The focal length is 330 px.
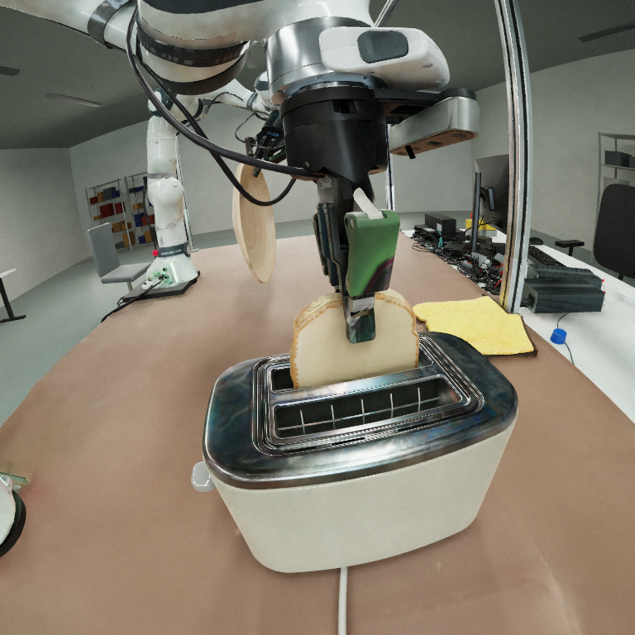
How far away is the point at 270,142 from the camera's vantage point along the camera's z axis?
73.1 centimetres

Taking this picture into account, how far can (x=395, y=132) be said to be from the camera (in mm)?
256

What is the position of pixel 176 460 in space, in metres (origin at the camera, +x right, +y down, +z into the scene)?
(-0.203, 0.206, 0.416)

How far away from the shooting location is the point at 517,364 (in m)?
0.542

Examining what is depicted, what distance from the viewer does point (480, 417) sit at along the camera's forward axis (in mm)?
204

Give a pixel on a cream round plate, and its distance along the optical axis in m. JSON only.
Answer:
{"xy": [250, 234], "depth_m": 0.773}

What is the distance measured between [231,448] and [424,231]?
153.9 cm

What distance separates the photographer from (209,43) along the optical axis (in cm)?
16.7

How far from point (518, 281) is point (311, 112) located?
2.252 feet

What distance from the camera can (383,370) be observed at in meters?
0.278

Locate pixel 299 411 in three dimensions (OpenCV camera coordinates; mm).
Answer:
(-14, 75, 257)

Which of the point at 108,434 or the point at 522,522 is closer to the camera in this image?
the point at 522,522

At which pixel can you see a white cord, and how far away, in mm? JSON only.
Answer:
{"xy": [343, 574], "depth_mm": 253}

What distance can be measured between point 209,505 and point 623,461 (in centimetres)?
56.5

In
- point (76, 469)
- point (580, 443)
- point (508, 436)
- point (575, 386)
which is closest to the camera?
point (508, 436)

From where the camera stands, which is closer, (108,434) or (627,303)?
(108,434)

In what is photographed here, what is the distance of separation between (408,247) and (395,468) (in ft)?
4.274

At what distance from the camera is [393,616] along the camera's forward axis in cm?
20.9

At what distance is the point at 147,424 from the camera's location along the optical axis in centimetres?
48.6
